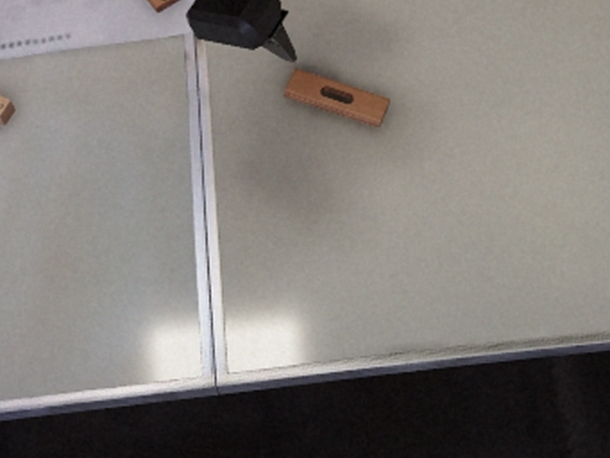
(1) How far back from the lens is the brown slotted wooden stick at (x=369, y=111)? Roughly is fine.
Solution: Approximately 92 cm
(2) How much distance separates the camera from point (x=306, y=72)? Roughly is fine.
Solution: Approximately 94 cm
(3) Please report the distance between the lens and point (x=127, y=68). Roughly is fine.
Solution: Approximately 96 cm
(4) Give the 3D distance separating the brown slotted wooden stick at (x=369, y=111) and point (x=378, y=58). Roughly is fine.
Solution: Approximately 6 cm
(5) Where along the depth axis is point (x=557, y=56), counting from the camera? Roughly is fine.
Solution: Approximately 95 cm
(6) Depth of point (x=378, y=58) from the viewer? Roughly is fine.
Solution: Approximately 96 cm
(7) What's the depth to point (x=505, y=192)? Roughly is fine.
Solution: Approximately 90 cm
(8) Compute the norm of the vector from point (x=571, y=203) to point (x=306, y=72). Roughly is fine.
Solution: Approximately 26 cm
